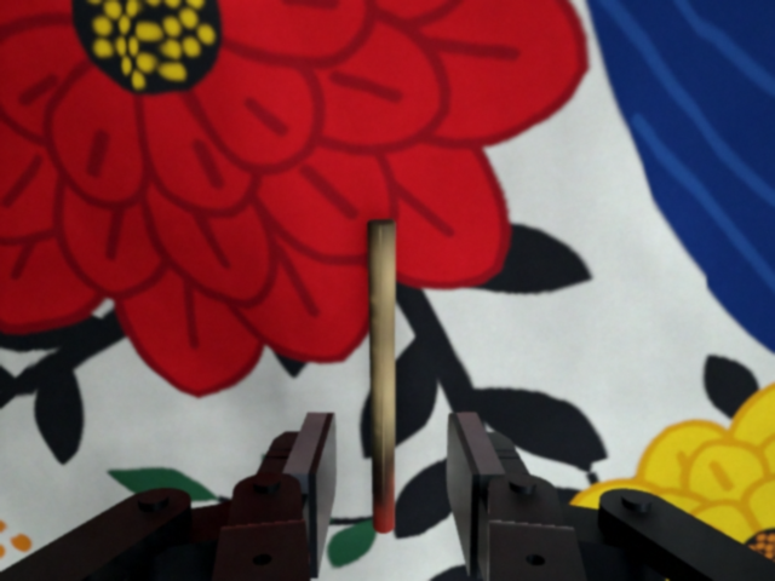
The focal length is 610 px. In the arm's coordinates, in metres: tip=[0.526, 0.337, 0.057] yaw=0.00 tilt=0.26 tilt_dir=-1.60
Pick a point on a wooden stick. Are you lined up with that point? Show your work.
Wooden stick: pixel (378, 229)
Where the gripper would land: (391, 391)
Error right in the image: about -0.003 m
Error up in the image: about 0.049 m
Image right, in the arm's axes = (cos(yaw), sin(yaw)) = (cos(0.00), sin(0.00)) = (1.000, 0.000)
Image up, in the arm's axes = (-sin(yaw), cos(yaw)) = (0.000, 1.000)
Move = error right * image right + error up * image up = -0.003 * (1.000, 0.000) + 0.049 * (0.000, 1.000) = (-0.003, 0.049) m
New position = tip + move = (0.526, 0.337) + (-0.003, 0.049) = (0.523, 0.386) m
Length of the move = sqrt((-0.003)^2 + 0.049^2) = 0.049 m
Lined up (within 0.02 m)? 0.049 >= 0.02, so no
